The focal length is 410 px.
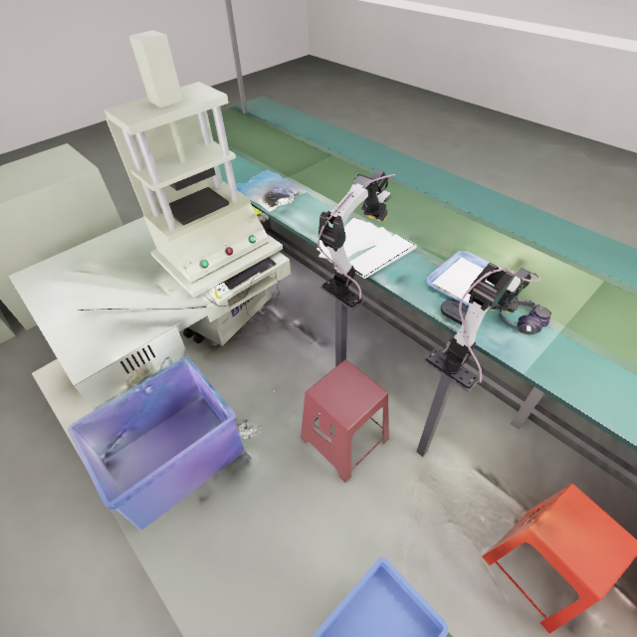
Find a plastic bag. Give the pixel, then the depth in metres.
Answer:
[271, 184], 2.550 metres

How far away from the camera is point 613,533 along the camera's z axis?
4.850ft

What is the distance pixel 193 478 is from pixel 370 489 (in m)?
0.871

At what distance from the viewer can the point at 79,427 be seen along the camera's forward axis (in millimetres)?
1950

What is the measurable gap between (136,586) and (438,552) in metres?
1.339

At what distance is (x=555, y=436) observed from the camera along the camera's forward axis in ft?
7.282

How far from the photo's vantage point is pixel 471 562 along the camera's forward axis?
1833mm

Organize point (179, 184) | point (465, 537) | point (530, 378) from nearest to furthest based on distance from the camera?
1. point (530, 378)
2. point (465, 537)
3. point (179, 184)

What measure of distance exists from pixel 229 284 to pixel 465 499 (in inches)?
64.07

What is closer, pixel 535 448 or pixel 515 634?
pixel 515 634

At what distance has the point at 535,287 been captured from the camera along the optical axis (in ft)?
6.309

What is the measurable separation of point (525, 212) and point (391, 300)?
1003 mm

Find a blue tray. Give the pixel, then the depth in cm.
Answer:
(465, 253), 205.5 cm

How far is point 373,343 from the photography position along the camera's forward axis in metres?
2.679

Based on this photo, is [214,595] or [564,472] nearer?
[214,595]

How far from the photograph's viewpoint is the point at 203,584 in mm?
1806

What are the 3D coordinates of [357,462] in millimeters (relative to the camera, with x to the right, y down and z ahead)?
(205, 748, 2154)

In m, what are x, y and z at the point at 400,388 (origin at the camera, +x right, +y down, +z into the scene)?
(0.485, 0.415, 2.447)

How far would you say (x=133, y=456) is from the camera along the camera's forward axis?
7.238ft

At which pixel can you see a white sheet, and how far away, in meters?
(371,263), 2.050 meters

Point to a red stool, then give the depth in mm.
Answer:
[336, 405], 1859 mm
